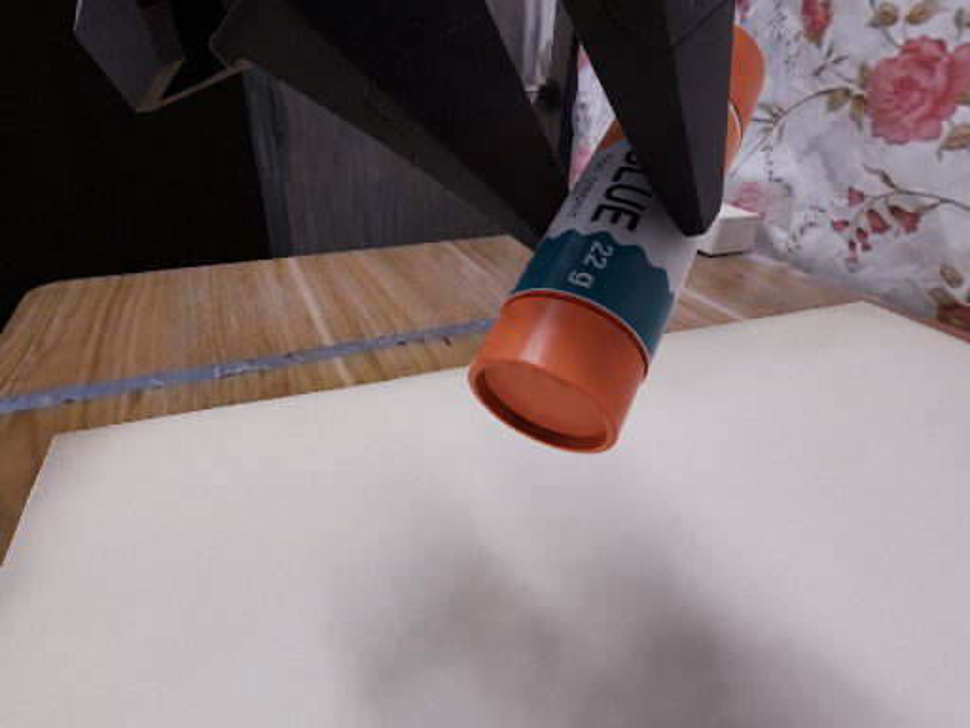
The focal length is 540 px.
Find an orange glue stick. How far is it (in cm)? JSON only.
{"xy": [582, 330], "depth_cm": 8.2}
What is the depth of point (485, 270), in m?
0.556
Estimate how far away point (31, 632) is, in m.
0.187
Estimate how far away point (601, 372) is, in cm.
8.0
